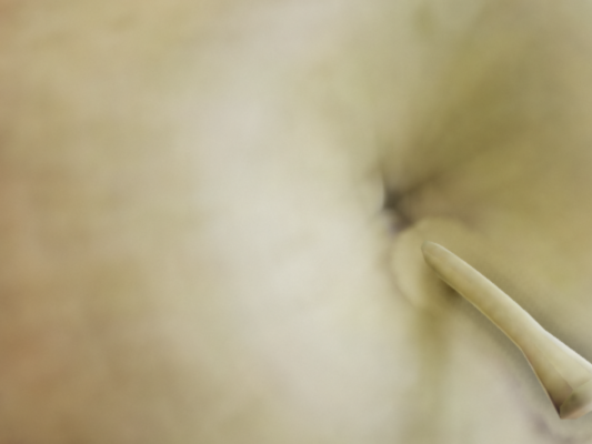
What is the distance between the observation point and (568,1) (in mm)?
45

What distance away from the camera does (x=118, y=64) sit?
3.9cm

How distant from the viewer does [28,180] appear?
0.121ft

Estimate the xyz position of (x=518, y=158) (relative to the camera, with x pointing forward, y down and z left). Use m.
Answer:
(0.047, -0.004, -0.014)

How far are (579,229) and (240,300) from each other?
21 millimetres

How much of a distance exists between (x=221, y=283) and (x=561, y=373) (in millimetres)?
17

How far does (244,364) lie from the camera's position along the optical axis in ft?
0.125

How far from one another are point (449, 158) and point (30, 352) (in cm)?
2.8

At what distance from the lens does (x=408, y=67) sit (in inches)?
1.84

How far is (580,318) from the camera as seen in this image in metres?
0.043

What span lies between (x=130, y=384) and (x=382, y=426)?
13mm

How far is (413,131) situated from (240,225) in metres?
0.015

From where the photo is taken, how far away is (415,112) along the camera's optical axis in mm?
48

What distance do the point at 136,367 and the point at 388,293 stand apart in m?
0.016

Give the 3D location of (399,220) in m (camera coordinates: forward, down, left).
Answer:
(0.050, 0.000, -0.007)

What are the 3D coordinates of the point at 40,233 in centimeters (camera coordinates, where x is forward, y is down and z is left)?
(3.7, 0.1, 1.3)

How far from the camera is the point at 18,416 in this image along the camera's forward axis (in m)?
0.037

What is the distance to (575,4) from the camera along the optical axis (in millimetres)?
45
